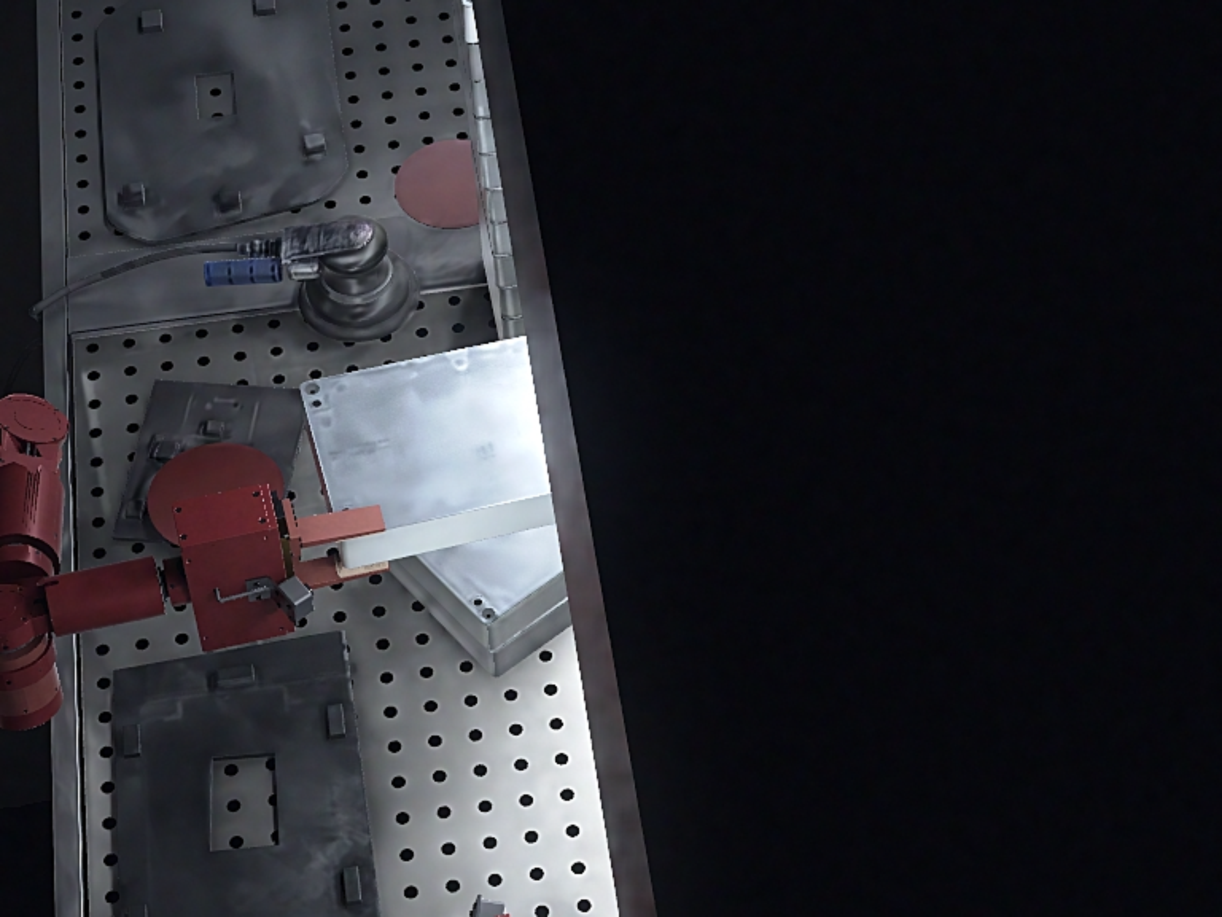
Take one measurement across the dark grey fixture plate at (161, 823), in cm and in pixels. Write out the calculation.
Real size ≈ 20.8 cm
Edge pixels: (116, 803), (362, 772)
Size in the image = √((362 − 116)² + (803 − 772)²) = 248 px
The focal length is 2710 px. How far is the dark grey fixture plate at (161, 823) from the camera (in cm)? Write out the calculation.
Depth = focal length × real size / size in the image = 2710 × 20.8 / 248 = 227.3 cm
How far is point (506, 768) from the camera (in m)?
2.31
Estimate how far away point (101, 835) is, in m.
2.28
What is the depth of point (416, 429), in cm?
212.8
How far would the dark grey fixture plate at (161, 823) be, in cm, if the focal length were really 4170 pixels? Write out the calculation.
Depth = focal length × real size / size in the image = 4170 × 20.8 / 248 = 349.7 cm
